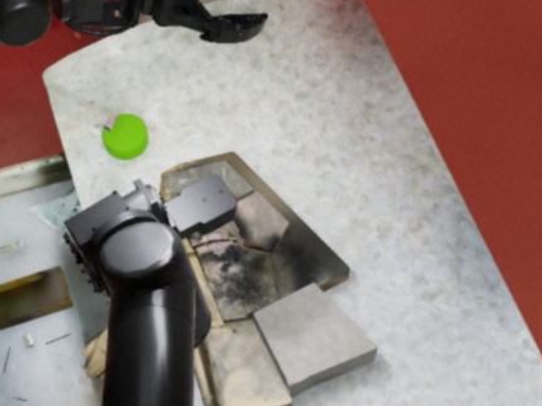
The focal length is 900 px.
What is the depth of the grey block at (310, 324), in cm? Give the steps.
True size ≈ 11.3 cm
Edges: (294, 292), (336, 376)
Size in pixels = √((336 - 294)² + (376 - 292)²) = 94 px
Depth = focal length · true size / size in pixels = 900 · 11.3 / 94 = 108.2 cm
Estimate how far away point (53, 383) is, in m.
1.346
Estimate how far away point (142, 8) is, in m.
1.148
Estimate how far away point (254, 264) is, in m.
1.107
